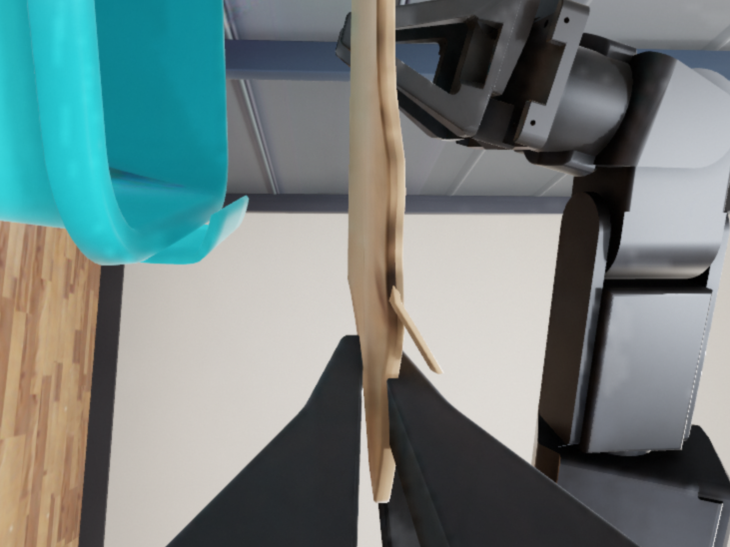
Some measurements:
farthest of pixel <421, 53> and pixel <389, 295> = pixel <421, 53>
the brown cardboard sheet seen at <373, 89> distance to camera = 7.9 cm
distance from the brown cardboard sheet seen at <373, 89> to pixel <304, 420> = 4.7 cm
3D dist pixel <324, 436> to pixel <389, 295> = 2.4 cm
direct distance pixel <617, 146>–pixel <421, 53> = 83.0 cm
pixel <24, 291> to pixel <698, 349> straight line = 175.0 cm
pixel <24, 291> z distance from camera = 158.6 cm
